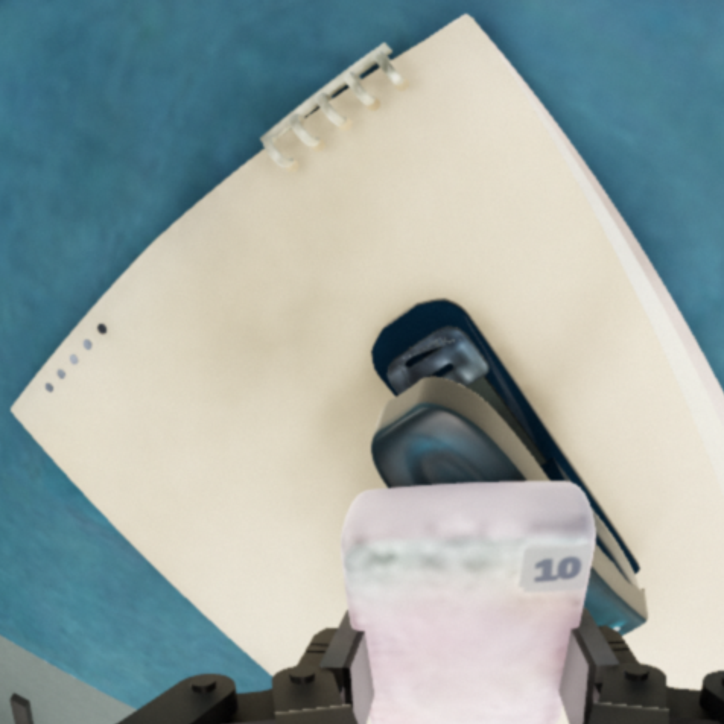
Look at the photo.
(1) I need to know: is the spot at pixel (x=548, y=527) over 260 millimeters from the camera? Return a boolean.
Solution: False
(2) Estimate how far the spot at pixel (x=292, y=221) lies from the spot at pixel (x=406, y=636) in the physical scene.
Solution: 118 millimeters
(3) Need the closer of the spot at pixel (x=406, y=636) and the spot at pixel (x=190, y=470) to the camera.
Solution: The spot at pixel (x=406, y=636)
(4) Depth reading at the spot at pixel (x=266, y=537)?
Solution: 226 millimeters
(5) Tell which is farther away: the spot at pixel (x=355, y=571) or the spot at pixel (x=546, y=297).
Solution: The spot at pixel (x=546, y=297)
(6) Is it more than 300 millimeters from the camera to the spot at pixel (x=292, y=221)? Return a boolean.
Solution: False
